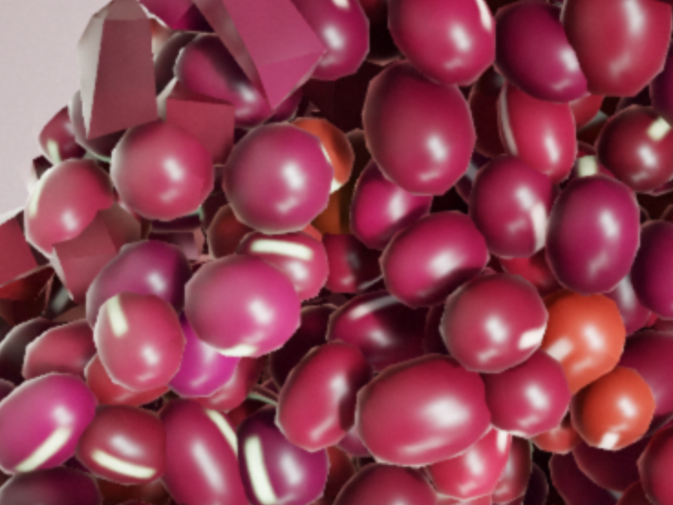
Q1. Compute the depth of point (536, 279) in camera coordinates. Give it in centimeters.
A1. Point (536, 279) sits about 8.8 centimeters away.

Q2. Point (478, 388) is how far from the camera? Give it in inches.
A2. It's 3.3 inches away.

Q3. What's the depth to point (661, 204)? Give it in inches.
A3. Roughly 3.7 inches from the viewpoint.

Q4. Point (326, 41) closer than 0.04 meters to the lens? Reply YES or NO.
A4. NO.

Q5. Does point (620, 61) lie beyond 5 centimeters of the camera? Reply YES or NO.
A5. YES.

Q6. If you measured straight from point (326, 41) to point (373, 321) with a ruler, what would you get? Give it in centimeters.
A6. roughly 2.0 centimeters

